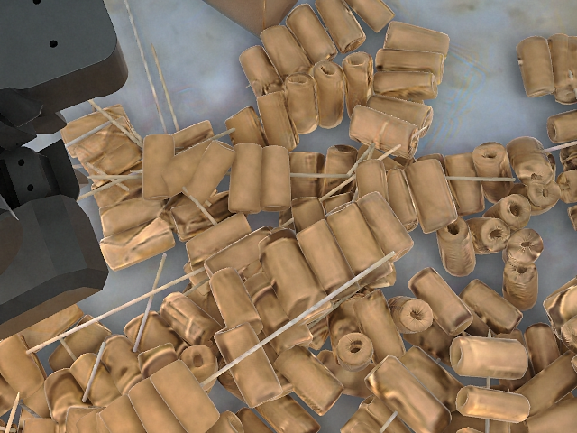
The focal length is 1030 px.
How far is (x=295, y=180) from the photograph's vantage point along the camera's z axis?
0.64 m

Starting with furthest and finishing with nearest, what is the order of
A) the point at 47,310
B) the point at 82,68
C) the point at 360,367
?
the point at 360,367
the point at 47,310
the point at 82,68

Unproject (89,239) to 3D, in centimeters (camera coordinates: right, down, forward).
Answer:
(-8.2, 0.9, 42.3)

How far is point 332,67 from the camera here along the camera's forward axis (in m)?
0.64

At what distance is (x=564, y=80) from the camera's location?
670mm

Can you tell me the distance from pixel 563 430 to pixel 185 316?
0.750ft

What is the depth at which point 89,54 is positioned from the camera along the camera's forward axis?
0.39 metres

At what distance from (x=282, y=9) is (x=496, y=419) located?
297 millimetres

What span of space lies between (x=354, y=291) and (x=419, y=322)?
0.04 metres

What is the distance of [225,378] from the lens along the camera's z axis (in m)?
0.61

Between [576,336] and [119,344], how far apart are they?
264 millimetres

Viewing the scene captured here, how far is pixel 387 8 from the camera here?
679 mm

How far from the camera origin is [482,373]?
584mm

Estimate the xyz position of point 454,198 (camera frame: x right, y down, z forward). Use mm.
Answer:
(106, -11, 653)

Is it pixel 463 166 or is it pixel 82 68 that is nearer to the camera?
pixel 82 68

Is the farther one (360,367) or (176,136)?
(176,136)

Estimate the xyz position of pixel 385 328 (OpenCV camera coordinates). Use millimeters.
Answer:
(56, 65, 597)

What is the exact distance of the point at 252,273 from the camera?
596 millimetres

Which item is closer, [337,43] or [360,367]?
[360,367]

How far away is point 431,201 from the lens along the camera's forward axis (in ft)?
2.04

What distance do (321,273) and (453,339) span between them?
0.09 m

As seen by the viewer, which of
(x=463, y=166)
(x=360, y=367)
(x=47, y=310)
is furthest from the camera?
(x=463, y=166)

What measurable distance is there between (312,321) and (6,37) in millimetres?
269
